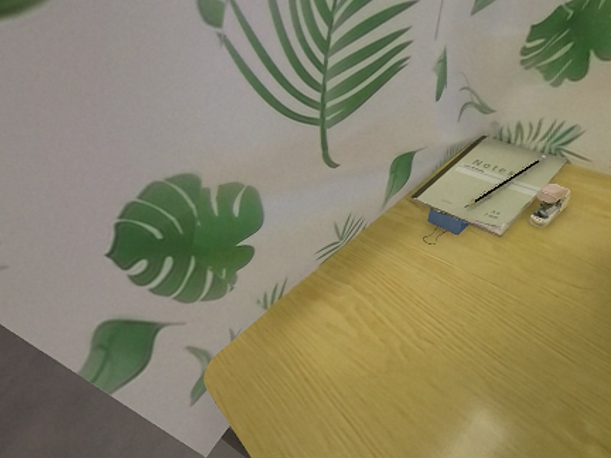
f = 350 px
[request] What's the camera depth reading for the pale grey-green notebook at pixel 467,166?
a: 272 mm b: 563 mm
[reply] b
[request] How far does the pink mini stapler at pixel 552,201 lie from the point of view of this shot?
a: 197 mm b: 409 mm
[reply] b
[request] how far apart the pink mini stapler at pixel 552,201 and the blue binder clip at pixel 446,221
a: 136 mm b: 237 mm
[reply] a
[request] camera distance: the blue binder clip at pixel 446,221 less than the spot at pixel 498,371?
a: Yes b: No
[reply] b
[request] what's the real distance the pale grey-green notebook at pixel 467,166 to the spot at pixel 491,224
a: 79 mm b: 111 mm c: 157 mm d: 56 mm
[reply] c
